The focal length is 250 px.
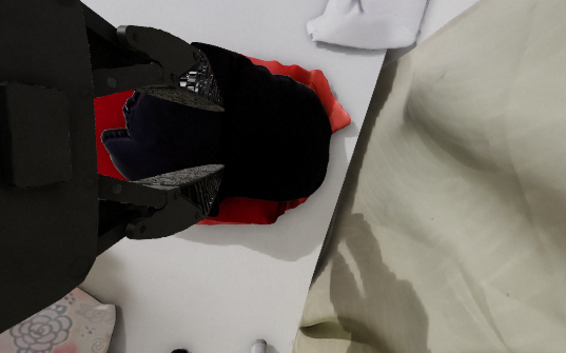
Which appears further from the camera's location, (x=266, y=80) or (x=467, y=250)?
(x=266, y=80)

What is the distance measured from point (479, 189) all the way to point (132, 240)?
1.081 ft

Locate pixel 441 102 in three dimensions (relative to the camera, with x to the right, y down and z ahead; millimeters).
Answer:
(120, -57, 173)

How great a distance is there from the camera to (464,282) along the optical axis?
0.455ft

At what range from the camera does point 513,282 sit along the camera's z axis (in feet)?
0.367

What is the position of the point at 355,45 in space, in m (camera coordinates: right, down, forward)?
(0.083, -0.147, 0.264)

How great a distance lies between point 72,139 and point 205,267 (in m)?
0.265

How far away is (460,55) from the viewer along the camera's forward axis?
0.176m

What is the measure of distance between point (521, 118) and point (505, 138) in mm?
14

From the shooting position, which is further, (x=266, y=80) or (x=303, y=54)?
(x=303, y=54)

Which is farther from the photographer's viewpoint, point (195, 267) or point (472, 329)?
point (195, 267)

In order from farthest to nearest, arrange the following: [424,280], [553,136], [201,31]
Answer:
1. [201,31]
2. [424,280]
3. [553,136]

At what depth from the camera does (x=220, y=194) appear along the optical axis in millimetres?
231

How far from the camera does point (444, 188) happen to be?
6.75 inches

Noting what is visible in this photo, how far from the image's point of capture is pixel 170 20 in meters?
0.263

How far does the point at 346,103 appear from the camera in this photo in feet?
0.919

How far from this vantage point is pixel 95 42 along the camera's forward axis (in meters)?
0.096

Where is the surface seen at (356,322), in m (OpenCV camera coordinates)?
(0.078, 0.148, 0.257)

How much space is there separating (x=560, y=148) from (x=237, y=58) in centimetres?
21.7

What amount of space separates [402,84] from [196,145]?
0.229 meters

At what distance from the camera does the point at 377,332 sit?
0.231 m

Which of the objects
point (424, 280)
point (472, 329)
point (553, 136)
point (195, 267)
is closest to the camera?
point (553, 136)

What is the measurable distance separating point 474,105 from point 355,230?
0.587ft
